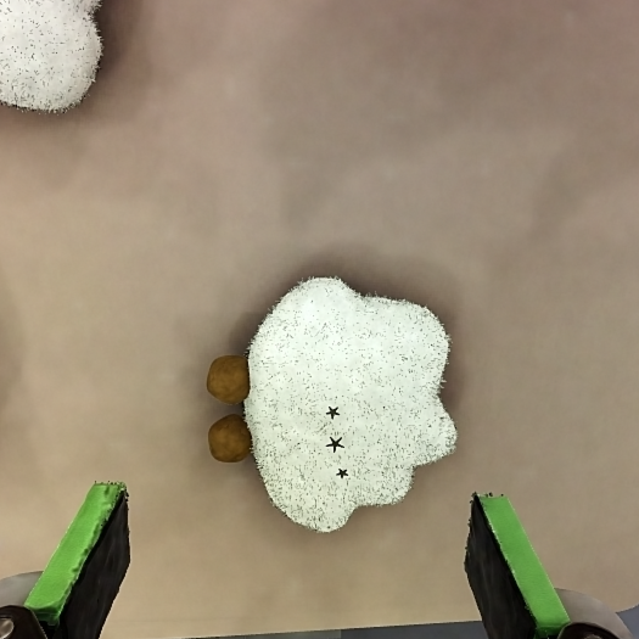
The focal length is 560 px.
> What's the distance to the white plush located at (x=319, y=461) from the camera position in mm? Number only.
211
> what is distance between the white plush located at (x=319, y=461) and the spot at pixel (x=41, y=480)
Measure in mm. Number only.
130
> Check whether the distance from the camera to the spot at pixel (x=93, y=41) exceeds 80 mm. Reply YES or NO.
YES.
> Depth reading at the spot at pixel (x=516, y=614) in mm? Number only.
108
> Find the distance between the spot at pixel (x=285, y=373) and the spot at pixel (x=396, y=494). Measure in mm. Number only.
71
